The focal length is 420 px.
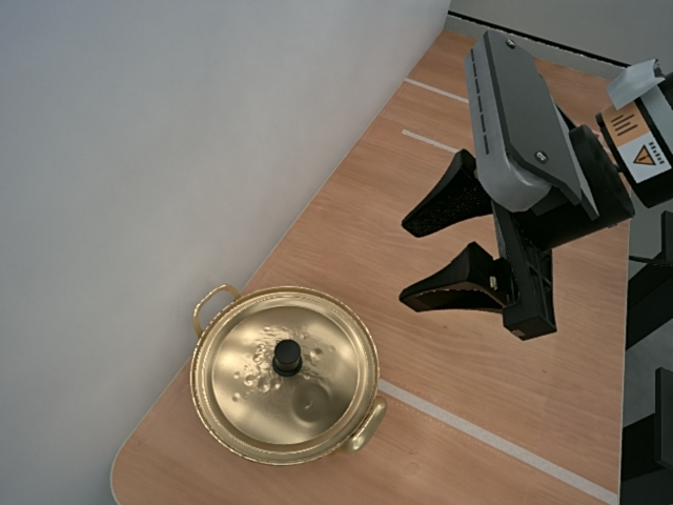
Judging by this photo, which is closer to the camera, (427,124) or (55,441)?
(55,441)

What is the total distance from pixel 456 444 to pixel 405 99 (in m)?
0.623

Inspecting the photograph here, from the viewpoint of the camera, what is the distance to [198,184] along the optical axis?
342 millimetres

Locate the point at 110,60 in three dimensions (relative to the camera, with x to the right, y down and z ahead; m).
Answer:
(-0.118, -0.100, 0.222)

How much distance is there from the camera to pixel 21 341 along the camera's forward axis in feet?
0.796

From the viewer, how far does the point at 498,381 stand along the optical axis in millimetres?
475

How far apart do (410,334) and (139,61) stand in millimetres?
387

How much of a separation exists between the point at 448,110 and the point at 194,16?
632 millimetres

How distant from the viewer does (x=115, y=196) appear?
0.865 feet

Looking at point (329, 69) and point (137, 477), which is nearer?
point (137, 477)

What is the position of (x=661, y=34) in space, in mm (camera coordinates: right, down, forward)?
(654, -438, 853)

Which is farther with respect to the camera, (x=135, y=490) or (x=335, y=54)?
(x=335, y=54)

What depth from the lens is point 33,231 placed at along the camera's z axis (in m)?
0.221

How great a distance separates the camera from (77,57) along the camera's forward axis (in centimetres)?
20.5

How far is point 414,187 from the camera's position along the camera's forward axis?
2.170ft

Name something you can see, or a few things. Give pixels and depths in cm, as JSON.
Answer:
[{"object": "gold pot", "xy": [353, 447], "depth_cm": 34.3}, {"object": "gold lid", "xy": [259, 388], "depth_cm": 37.0}]

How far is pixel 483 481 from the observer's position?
40.9cm

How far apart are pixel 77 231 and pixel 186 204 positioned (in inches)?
3.91
